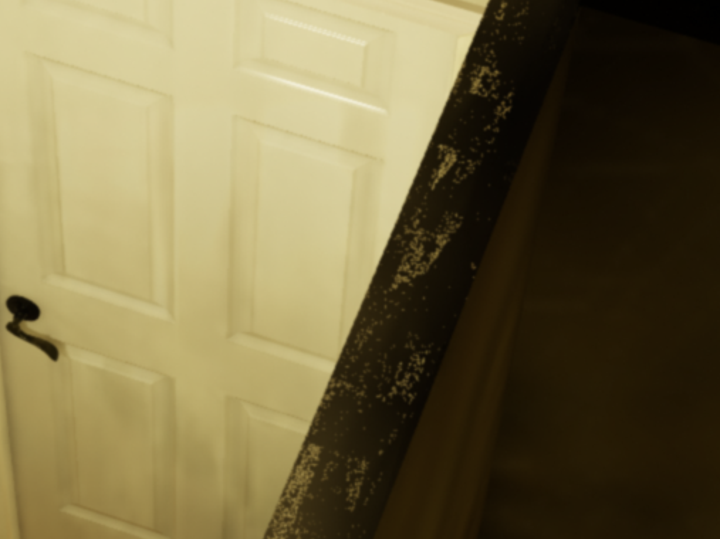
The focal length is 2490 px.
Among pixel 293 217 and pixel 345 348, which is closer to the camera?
pixel 345 348

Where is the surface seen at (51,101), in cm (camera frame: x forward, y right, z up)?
(400.1, -49.5, 27.0)

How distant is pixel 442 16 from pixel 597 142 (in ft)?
1.242

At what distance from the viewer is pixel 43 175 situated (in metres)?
4.176

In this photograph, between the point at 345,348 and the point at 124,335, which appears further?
the point at 124,335

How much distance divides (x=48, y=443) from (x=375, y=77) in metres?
1.458

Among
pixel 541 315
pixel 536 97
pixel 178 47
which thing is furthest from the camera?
pixel 178 47

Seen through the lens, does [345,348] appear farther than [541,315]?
No

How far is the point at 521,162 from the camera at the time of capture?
2.821 meters

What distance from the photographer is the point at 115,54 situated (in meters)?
3.845

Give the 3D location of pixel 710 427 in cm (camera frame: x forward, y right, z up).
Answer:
(351.6, 49.4, -22.3)

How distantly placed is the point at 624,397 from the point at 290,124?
2.292 ft

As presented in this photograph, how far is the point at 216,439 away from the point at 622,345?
4.482 feet

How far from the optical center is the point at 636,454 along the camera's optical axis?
3.628 meters

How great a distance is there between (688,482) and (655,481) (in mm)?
51

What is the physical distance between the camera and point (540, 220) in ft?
10.762

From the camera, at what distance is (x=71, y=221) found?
4.239 meters

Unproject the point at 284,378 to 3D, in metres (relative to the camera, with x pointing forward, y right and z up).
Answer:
(4.390, -0.133, -0.191)

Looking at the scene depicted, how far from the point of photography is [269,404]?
4476 mm

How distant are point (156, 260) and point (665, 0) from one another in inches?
59.43

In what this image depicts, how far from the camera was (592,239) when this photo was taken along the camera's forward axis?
10.742 feet

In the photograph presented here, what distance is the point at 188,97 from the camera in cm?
386.7

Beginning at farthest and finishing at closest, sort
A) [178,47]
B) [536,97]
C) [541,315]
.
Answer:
[178,47], [541,315], [536,97]
